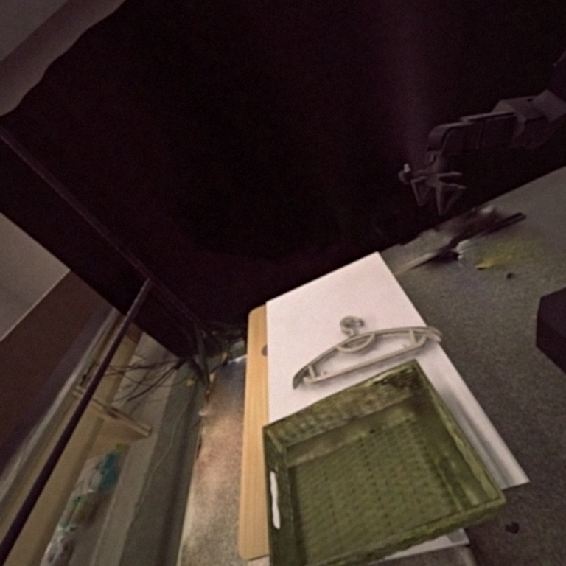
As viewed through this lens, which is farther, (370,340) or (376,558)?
(370,340)

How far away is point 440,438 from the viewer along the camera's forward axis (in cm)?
58.4

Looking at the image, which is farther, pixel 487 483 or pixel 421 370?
pixel 421 370

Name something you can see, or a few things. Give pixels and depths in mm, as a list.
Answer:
- green woven basket (332, 464): 647 mm

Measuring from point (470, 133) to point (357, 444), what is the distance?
79.4 cm

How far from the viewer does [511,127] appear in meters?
0.717

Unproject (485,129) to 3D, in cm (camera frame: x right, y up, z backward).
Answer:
(50.1, 38.0, -69.4)

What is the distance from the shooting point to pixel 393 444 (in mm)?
617

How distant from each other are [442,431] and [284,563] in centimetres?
39.5

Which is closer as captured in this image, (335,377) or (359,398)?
(359,398)

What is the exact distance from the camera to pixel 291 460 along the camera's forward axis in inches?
27.51

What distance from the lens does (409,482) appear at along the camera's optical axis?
558mm

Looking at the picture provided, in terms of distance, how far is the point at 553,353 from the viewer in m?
1.054

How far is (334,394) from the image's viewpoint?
0.631 metres

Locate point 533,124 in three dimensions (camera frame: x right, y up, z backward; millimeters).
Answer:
(636, 402, -713)

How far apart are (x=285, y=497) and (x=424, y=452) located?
1.020ft

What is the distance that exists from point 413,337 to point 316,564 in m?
0.510

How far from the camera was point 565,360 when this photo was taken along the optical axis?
1001 millimetres
